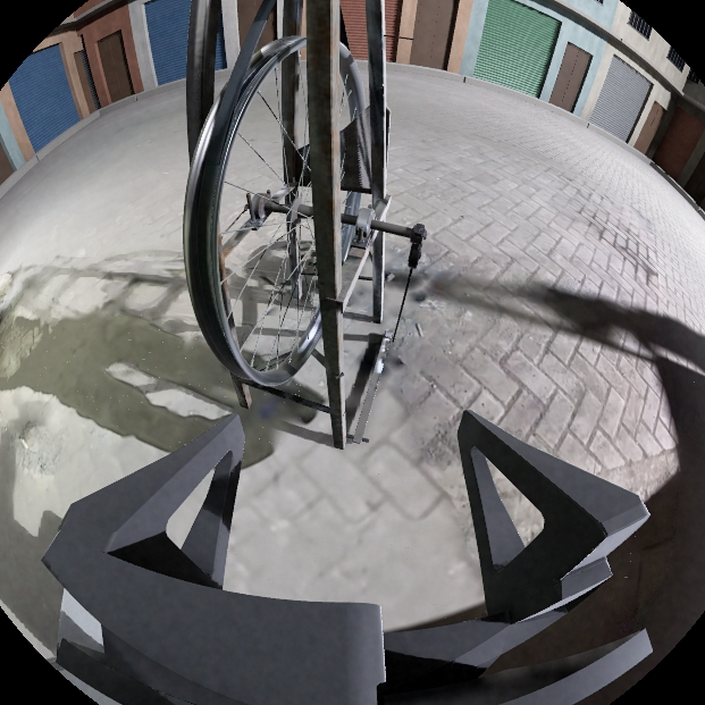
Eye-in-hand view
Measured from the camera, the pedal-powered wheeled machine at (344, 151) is 51.7 cm away.
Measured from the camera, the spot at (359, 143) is 49.5 cm away.
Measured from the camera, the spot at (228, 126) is 20.0 cm away.
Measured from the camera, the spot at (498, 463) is 8.2 cm away.
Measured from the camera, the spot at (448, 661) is 4.8 cm away.
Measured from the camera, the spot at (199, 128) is 26.4 cm away.
